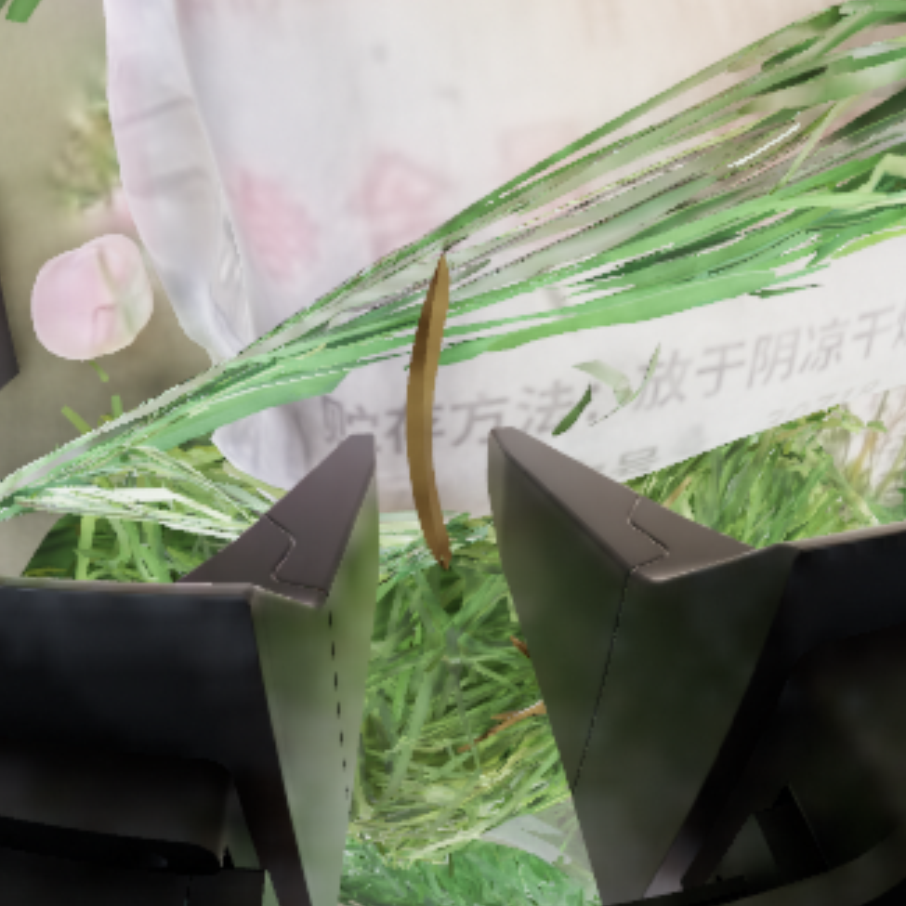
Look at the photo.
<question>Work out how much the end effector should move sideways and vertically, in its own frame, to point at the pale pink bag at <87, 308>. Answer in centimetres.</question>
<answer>16.5cm left, 5.0cm down</answer>
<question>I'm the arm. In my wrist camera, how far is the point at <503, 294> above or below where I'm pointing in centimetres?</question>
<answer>1.8cm up</answer>
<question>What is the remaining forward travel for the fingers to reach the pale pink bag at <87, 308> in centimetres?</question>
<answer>25.9cm</answer>
